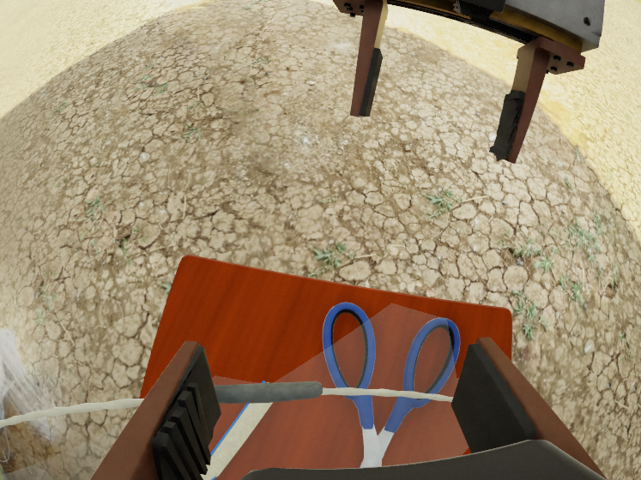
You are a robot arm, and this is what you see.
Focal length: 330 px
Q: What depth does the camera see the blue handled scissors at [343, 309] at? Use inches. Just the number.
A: 8.3
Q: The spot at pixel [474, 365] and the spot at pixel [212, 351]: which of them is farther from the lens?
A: spot at pixel [212, 351]
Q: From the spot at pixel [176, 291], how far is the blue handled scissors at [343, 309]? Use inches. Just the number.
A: 4.8
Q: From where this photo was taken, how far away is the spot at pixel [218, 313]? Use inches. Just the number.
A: 8.6
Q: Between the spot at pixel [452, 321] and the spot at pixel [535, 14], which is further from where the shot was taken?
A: spot at pixel [452, 321]
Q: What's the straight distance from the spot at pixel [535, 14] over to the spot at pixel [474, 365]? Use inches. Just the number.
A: 6.0
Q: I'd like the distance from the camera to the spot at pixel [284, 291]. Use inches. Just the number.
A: 8.9
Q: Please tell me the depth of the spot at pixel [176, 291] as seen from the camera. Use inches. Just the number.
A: 8.8
